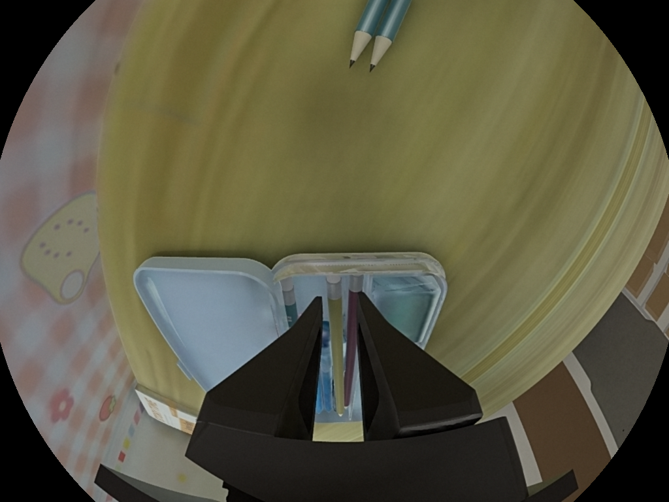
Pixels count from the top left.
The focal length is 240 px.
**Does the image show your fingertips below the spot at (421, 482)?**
No.

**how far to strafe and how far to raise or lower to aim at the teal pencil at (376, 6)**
The move is 1.3 cm to the right and 13.3 cm up.

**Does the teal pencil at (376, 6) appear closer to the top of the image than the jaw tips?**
Yes.

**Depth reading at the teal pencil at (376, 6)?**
The depth is 5.6 cm.

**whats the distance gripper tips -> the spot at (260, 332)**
That's about 5.8 cm.

